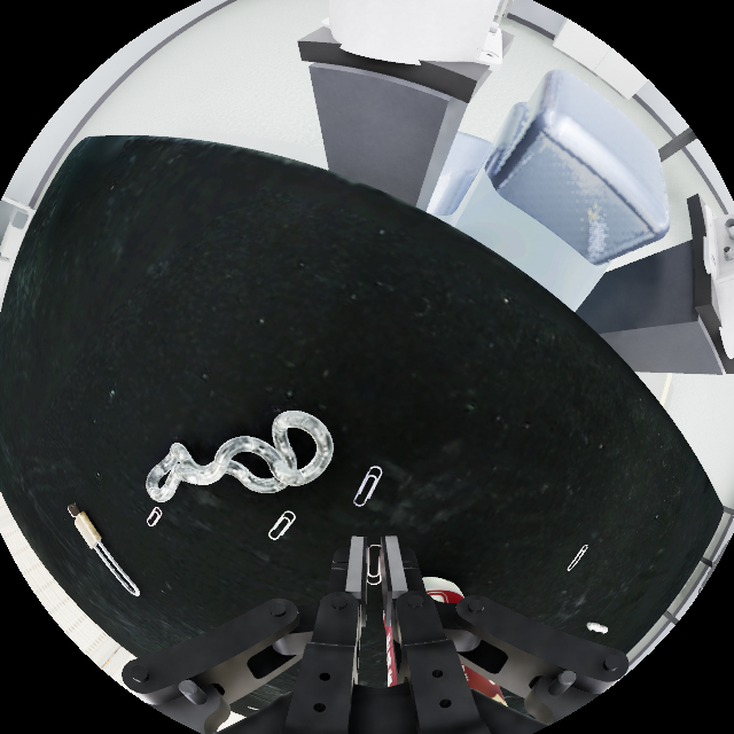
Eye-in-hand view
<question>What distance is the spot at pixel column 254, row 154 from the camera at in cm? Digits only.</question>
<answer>14.6</answer>
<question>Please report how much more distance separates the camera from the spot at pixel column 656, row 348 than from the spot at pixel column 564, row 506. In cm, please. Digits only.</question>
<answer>10.4</answer>
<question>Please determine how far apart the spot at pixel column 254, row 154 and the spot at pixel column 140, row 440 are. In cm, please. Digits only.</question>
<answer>22.1</answer>
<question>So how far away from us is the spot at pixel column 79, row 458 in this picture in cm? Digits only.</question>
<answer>14.8</answer>
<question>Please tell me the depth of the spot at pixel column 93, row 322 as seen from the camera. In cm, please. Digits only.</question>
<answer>14.7</answer>
